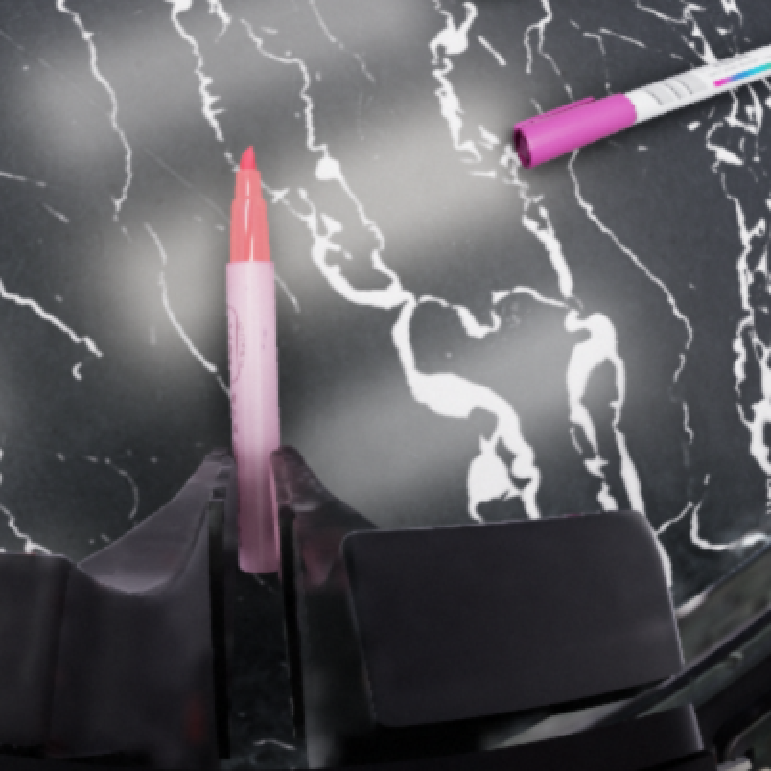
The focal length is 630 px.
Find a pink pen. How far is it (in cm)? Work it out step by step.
Pixel: (256, 486)
Endpoints: (246, 149), (260, 573)
Apparent size = √((260 − 246)² + (573 − 149)²) = 424 px
True size ≈ 10.0 cm
Distance = focal length × true size ÷ apparent size = 630 × 10.0 ÷ 424 = 14.9 cm
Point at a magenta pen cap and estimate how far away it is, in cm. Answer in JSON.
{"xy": [534, 150], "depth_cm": 15.6}
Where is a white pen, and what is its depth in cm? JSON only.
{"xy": [770, 58], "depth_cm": 15.8}
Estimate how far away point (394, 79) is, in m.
0.164
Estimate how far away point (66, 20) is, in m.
0.159
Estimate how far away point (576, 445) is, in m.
0.173
